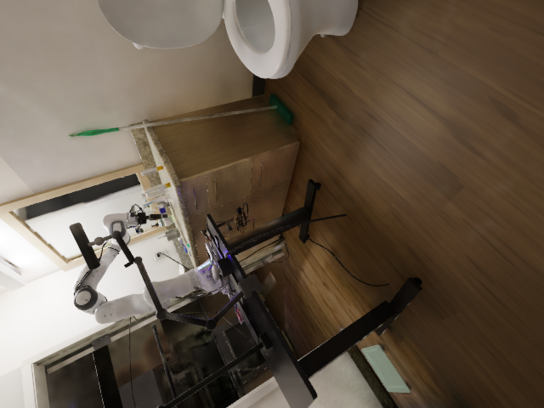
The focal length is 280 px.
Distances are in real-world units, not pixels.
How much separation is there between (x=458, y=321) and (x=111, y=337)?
2333 millimetres

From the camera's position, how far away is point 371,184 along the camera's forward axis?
4.558 ft

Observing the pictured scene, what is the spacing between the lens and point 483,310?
43.52 inches

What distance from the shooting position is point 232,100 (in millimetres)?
1892

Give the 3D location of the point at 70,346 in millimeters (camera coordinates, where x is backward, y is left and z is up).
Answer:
(-1975, 1432, -1014)

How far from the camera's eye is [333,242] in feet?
6.236

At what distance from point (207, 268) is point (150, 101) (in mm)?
1013

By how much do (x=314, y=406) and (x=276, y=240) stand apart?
50.11 inches

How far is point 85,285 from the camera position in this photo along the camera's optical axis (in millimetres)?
1452

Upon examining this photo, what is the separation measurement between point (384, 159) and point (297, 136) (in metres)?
0.672

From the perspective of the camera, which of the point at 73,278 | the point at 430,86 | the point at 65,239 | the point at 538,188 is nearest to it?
the point at 538,188

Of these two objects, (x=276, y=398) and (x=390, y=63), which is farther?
(x=276, y=398)

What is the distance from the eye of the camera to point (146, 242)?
2.482 m

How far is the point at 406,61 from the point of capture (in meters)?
1.013

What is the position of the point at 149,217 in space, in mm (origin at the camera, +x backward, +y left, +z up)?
(-1716, 760, -82)

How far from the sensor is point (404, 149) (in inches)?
45.44

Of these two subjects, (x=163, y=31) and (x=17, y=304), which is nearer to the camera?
(x=163, y=31)

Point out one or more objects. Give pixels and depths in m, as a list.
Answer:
- bathroom scale (377,360): 1.896 m
- wooden cabinet (276,169): 1.813 m
- green mop (287,113): 1.764 m
